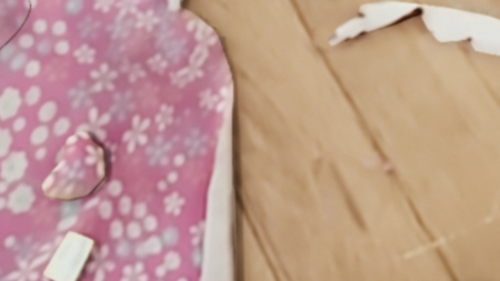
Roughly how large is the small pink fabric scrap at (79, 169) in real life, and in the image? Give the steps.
Actual size ≈ 2.2 cm
Edges: (61, 200), (95, 143)
Size in the image = sqrt((95 - 61)^2 + (200 - 143)^2) = 66 px
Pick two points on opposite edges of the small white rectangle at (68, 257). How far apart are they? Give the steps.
Actual size ≈ 1.0 cm
Edges: (56, 252), (84, 265)
Size in the image = sqrt((84 - 56)^2 + (265 - 252)^2) = 31 px
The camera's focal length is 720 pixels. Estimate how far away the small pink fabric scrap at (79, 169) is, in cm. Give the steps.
Distance = focal length * actual size / size in the image = 720 * 2.2 / 66 = 24.0 cm
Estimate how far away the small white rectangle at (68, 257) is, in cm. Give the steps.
Distance = focal length * actual size / size in the image = 720 * 1.0 / 31 = 23.2 cm
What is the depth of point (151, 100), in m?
0.262
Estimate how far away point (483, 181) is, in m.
0.252
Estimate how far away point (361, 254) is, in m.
0.241
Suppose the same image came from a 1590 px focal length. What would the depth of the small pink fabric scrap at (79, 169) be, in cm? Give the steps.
Distance = focal length * actual size / size in the image = 1590 * 2.2 / 66 = 53.0 cm
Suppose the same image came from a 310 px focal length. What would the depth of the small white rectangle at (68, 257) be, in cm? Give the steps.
Distance = focal length * actual size / size in the image = 310 * 1.0 / 31 = 10.0 cm
